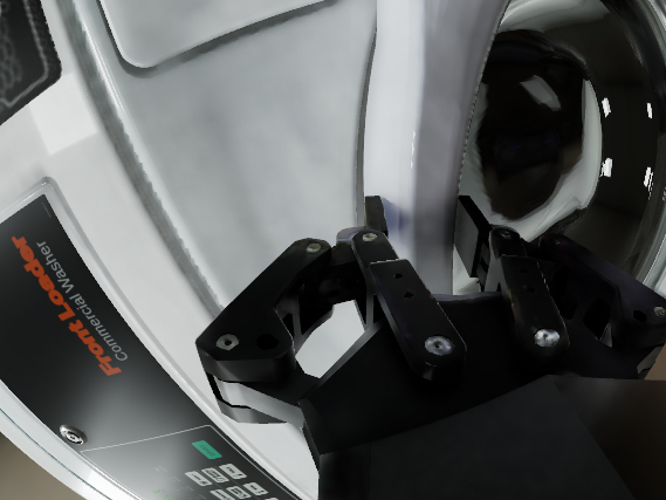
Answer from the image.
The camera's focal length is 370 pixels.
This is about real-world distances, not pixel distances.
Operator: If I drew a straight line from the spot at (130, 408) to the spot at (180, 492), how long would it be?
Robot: 0.115 meters.
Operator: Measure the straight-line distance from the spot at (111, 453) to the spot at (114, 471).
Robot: 0.030 meters.
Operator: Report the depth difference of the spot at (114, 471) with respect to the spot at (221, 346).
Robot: 0.144 meters.
